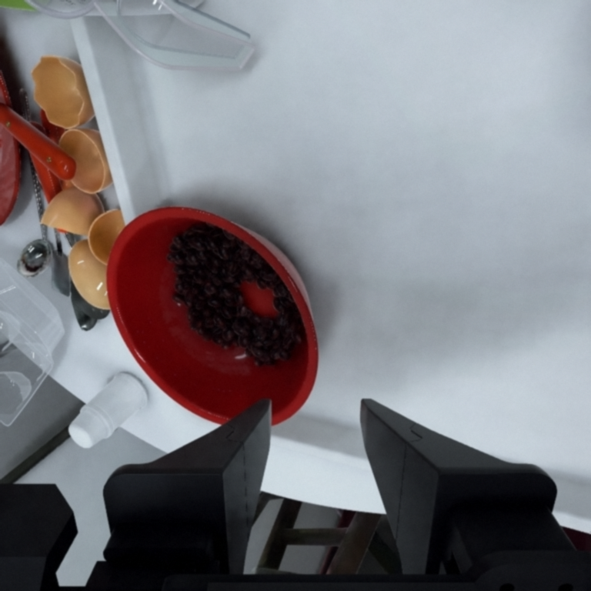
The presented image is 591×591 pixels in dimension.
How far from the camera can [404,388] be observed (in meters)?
0.312

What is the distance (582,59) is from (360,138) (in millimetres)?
106

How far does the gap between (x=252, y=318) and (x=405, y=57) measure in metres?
0.195

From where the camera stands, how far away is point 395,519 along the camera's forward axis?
13.6cm

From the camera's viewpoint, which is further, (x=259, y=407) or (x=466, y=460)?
(x=259, y=407)

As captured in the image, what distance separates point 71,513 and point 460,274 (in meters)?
0.228

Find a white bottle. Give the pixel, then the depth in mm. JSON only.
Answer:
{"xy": [118, 405], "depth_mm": 427}

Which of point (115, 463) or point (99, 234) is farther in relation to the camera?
point (115, 463)

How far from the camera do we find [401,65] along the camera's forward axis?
224mm

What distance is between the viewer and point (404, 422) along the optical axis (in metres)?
0.142

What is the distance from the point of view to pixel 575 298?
0.782ft

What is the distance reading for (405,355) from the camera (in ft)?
0.983

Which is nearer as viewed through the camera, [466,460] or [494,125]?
[466,460]

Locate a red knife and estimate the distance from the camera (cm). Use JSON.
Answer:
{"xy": [45, 146], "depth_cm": 29.8}

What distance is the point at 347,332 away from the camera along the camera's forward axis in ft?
1.020

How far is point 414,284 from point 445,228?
1.59 inches

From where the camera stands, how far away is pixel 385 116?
23.8 centimetres

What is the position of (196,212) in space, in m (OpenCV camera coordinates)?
(-0.056, -0.047, 0.249)

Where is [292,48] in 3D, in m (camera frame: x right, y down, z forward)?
(-0.001, -0.136, 0.242)
